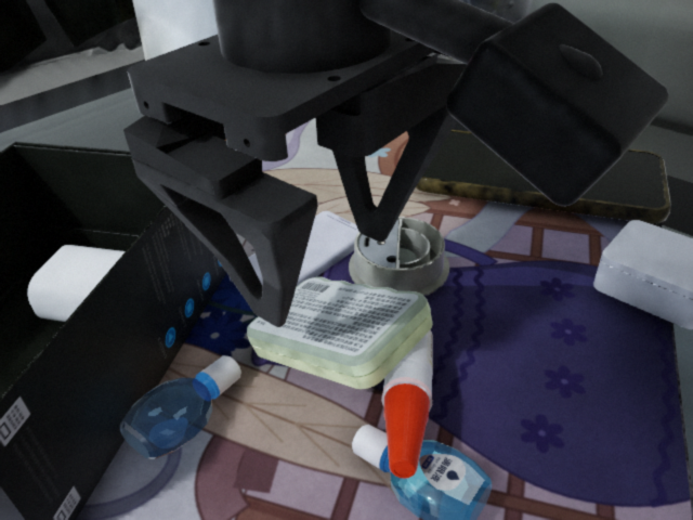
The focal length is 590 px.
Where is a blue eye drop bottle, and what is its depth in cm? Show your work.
Location: (185, 414)
Endpoints: (154, 387), (190, 439)
Size in pixels = √((190 - 154)² + (439 - 387)²) = 63 px
Physical size ≈ 2.8 cm
Distance = focal length × physical size / size in pixels = 590 × 2.8 / 63 = 26.2 cm
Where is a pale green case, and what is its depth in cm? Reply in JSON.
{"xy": [362, 343], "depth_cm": 24.1}
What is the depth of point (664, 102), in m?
0.150
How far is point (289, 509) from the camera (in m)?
0.227
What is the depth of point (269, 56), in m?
0.173
